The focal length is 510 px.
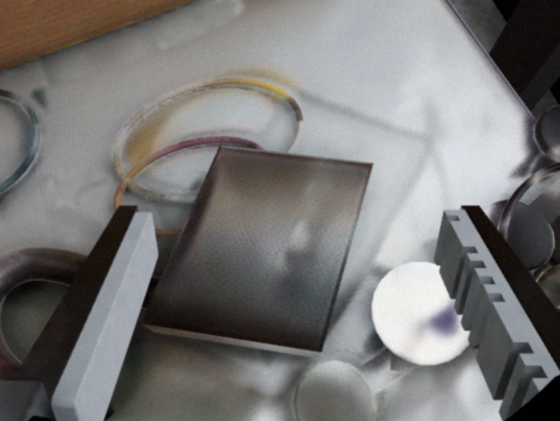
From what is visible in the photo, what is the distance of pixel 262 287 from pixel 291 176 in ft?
0.084

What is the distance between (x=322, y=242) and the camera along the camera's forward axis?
0.107 metres

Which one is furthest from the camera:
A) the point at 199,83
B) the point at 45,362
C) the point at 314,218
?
the point at 199,83

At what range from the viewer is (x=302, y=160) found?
0.114 m

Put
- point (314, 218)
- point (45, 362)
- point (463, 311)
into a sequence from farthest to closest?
point (314, 218) → point (463, 311) → point (45, 362)

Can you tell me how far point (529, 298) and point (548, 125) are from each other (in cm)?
7.1

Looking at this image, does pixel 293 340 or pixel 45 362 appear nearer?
pixel 45 362

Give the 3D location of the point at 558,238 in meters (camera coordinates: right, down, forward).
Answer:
(0.065, 0.006, 0.119)

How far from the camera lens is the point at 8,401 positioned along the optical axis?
0.056m

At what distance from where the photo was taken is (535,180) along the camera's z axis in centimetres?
11.6

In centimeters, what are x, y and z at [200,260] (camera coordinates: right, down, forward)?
(-1.7, 1.0, 10.6)

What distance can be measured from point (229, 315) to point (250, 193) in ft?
0.088

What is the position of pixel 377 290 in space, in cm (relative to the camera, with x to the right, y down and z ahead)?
(2.1, 1.7, 11.0)

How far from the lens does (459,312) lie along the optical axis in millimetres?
90

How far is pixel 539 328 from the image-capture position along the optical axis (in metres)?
0.071

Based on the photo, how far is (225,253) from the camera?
106 mm

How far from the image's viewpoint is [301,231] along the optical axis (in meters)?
0.108

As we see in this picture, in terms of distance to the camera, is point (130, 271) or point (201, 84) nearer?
point (130, 271)

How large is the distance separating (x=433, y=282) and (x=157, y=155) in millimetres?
73

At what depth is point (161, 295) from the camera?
0.103m

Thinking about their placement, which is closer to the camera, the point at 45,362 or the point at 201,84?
the point at 45,362

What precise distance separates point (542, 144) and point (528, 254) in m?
0.033

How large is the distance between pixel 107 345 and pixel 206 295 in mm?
32
